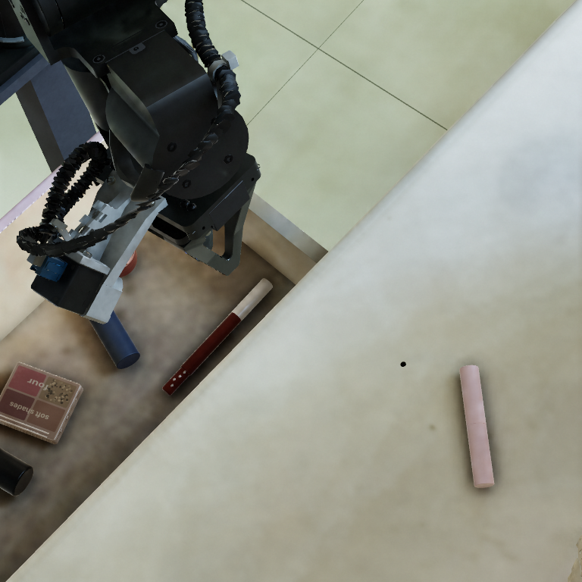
Input: How far does the dark red cosmetic pen at pixel (172, 384) sit from the eyeshadow palette at pixel (44, 396)? I need it in mm. Format: JSON
Output: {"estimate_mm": 105}
Input: How far does point (10, 409) sit from the pink cosmetic tube at pixel (481, 446)? I need it in mm. Format: JSON
Output: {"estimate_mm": 390}
Input: How far does point (385, 247) sit from point (511, 20)? I need it in mm. Format: JSON
Output: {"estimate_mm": 1097}
Input: How far does point (73, 250) sit from point (9, 26)? I need it in mm. Format: JSON
Output: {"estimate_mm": 338}
